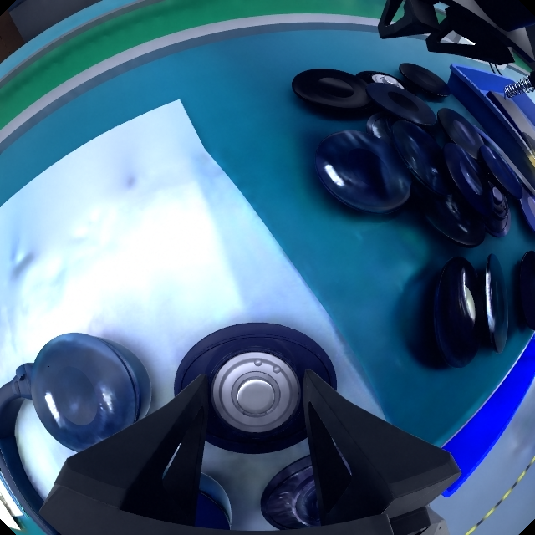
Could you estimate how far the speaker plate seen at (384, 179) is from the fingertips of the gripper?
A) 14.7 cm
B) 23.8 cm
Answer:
A
